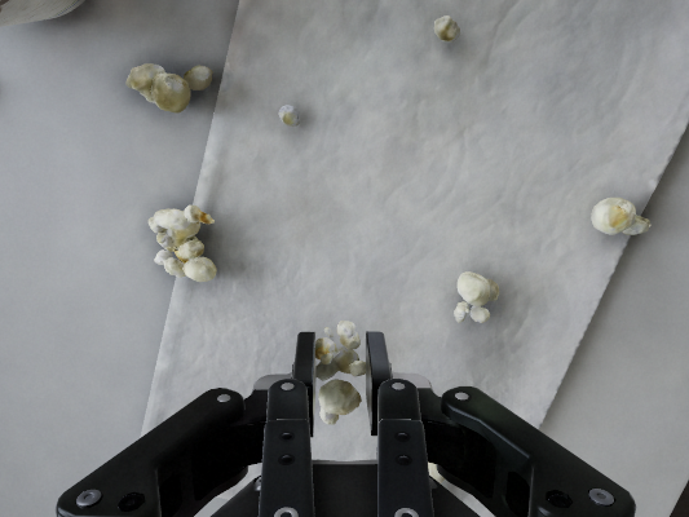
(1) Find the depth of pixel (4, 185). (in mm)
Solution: Roughly 238 mm.
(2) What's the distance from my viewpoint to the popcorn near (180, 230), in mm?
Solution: Roughly 233 mm.
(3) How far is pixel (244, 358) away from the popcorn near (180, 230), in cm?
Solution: Roughly 6.8 cm.
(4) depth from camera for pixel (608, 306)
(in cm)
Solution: Roughly 26.5 cm.
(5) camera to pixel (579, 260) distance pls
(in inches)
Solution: Roughly 10.0 in.
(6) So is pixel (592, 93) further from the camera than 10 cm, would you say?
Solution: Yes.
